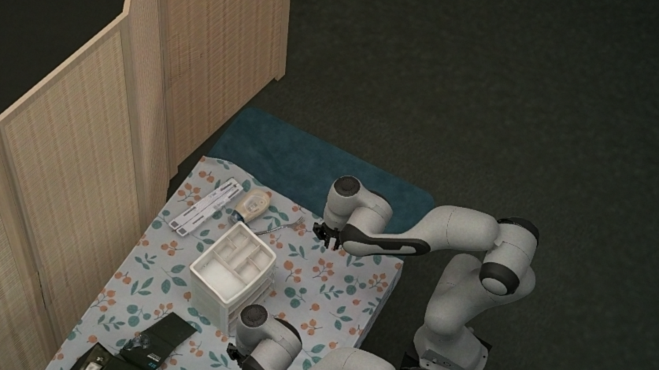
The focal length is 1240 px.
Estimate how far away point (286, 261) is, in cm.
388.8
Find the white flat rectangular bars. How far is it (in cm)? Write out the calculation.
Pixel: (190, 216)
Edges: (176, 230), (240, 184)
Size in the image = √((240 − 176)² + (230 − 184)²) = 79 px
Real size ≈ 26.2 cm
Distance from the camera = focal length × real size ÷ size in the image = 1240 × 26.2 ÷ 79 = 411.2 cm
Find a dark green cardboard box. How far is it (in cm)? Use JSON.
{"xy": [151, 348], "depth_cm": 370.9}
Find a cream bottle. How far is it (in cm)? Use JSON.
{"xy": [260, 201], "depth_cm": 394.9}
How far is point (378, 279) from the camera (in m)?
3.862
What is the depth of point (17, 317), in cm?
373.6
